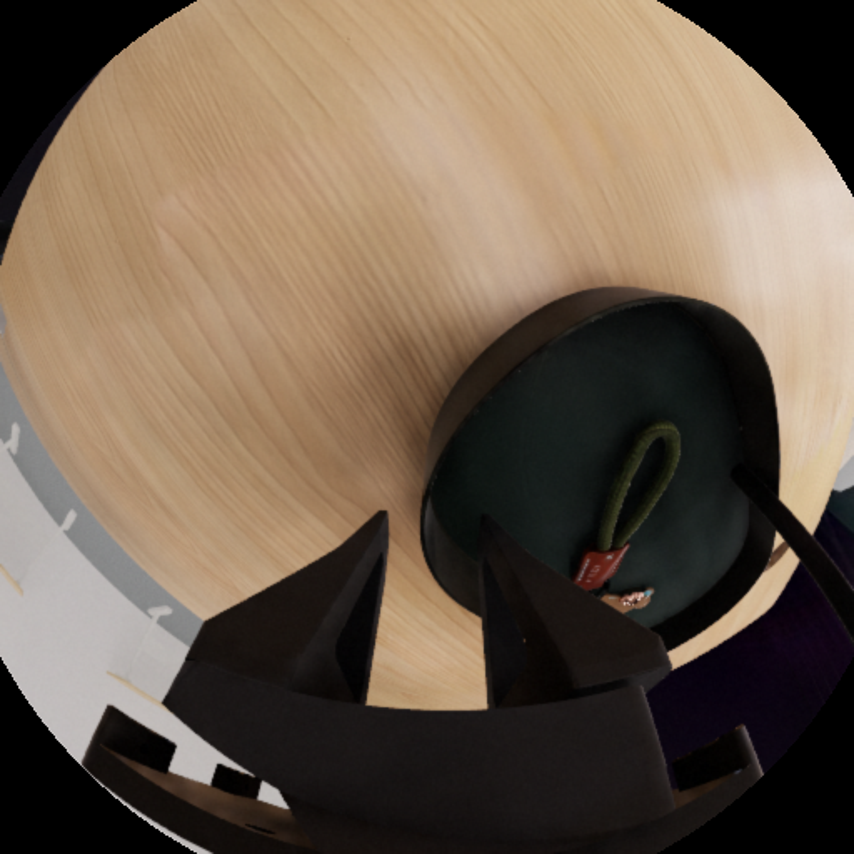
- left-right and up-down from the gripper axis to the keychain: Right: 0.086 metres / down: 0.044 metres.
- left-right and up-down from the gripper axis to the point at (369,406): Left: 0.024 metres / up: 0.036 metres.
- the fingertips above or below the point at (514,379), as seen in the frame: Below.
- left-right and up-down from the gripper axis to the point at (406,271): Left: 0.010 metres / up: 0.082 metres.
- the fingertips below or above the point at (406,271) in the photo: Below.
